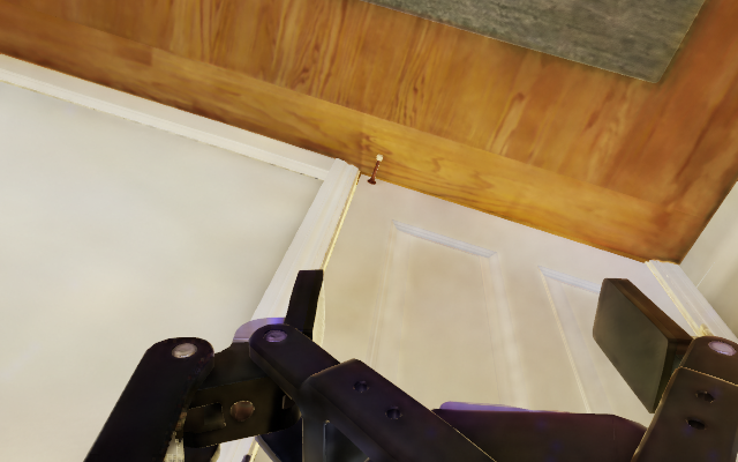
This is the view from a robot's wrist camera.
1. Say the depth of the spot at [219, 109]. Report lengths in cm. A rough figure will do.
132 centimeters
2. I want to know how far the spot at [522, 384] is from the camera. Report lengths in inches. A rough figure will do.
31 inches
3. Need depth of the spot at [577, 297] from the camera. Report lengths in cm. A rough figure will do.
109 centimeters
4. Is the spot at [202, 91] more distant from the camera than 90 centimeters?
Yes
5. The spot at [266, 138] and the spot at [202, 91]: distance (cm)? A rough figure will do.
20 centimeters
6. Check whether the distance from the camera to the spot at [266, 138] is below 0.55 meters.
No
